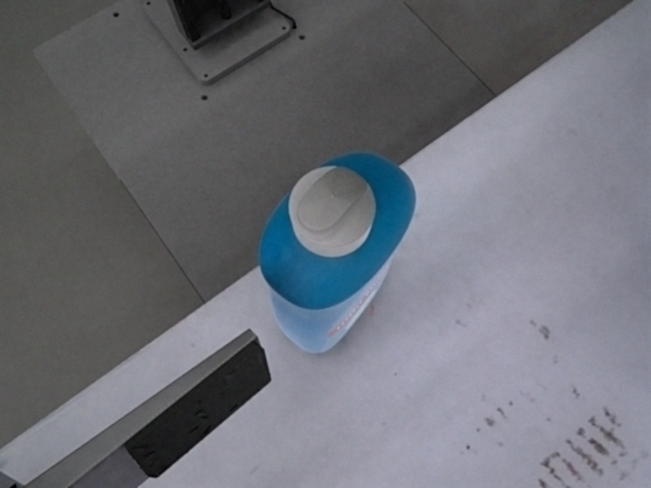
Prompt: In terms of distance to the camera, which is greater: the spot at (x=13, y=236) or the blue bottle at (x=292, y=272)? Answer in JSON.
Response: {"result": "spot at (x=13, y=236)"}

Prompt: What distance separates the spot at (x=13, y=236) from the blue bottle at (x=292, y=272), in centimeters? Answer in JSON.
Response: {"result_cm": 108.2}

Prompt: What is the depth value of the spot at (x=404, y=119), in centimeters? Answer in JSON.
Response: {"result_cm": 79.8}

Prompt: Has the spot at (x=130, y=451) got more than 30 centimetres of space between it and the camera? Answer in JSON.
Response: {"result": false}

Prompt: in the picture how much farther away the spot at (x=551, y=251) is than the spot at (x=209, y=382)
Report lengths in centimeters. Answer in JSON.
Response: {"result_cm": 23.9}

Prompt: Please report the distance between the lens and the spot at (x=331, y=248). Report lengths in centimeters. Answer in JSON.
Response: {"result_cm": 19.1}

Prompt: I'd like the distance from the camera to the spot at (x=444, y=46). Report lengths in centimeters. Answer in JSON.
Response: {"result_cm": 83.9}

